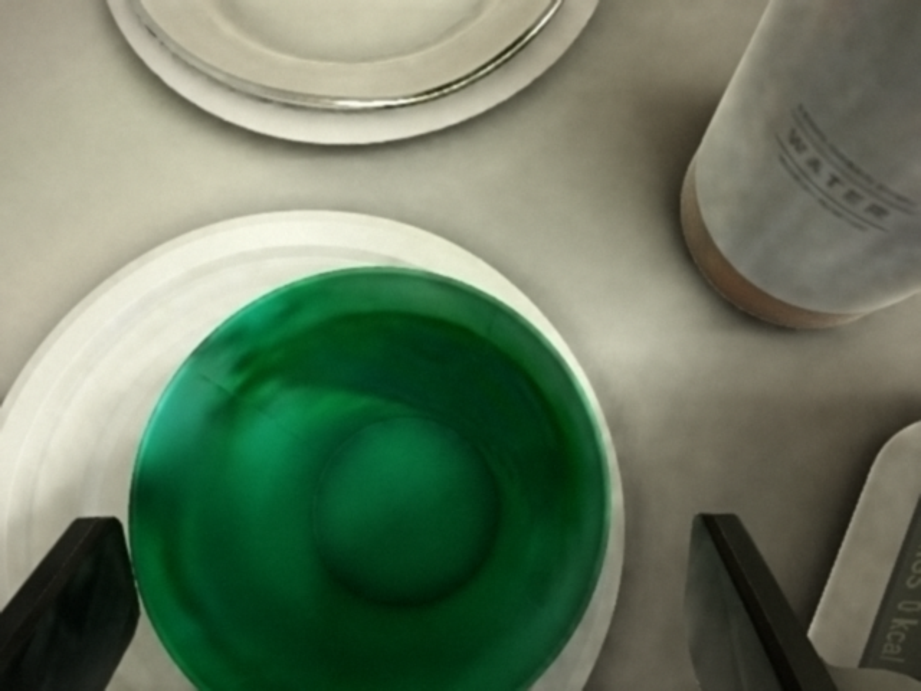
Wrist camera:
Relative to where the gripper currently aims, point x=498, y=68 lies 2 centimeters right and 7 centimeters up.
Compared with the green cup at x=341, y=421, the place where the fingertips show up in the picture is lower.
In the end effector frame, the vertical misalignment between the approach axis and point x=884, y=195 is 5 centimeters up.
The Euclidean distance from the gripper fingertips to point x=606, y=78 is 18 centimeters.
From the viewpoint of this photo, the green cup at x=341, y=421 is 19 centimeters away.
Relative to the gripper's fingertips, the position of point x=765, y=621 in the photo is lower.
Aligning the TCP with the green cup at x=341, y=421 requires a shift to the left.
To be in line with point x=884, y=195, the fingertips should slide 9 centimeters right.
